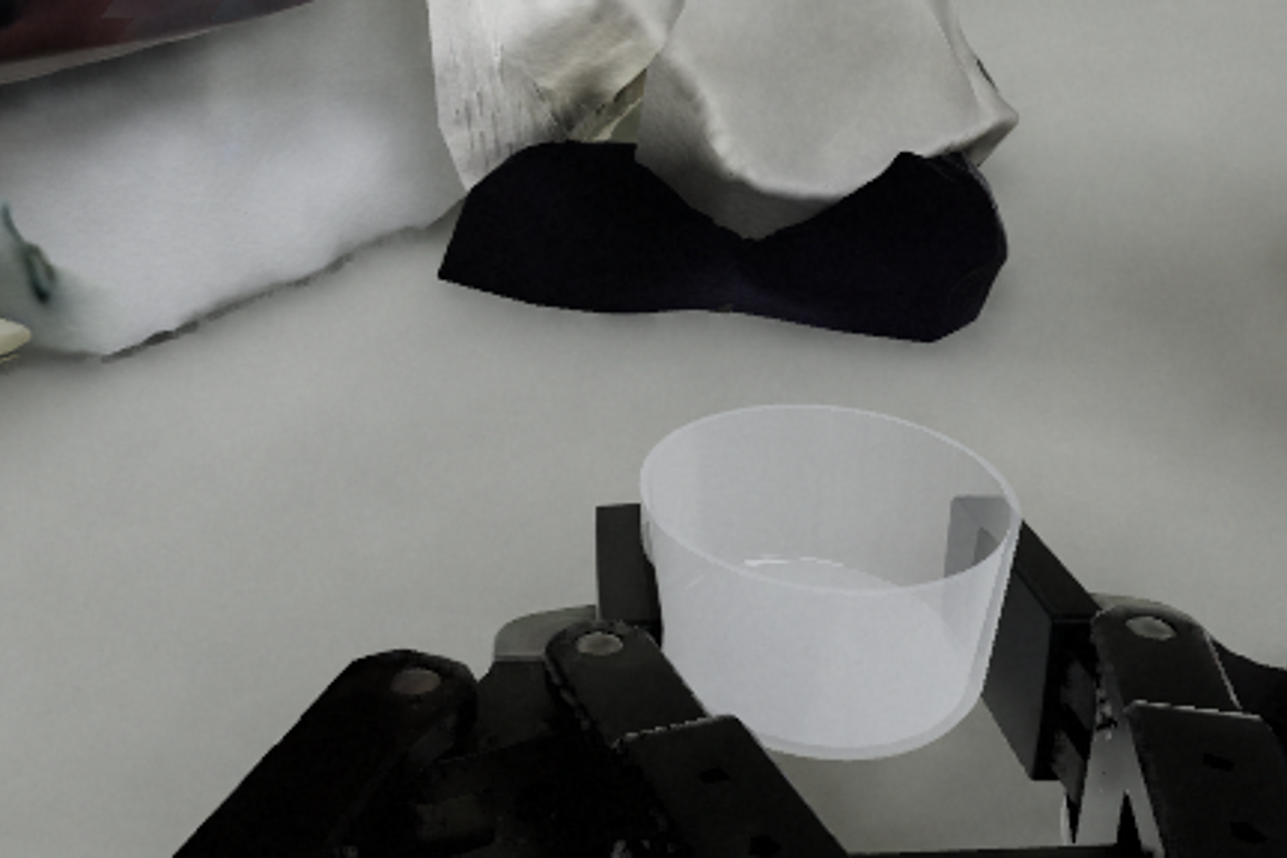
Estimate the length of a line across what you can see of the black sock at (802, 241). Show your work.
Physical span: about 14.7 cm
Endpoints: (453, 231), (1006, 247)
Apparent span = sqrt((1006 - 453)^2 + (247 - 231)^2) = 553 px
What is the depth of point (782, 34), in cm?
30.0
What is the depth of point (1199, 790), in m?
0.093
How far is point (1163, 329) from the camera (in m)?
0.303
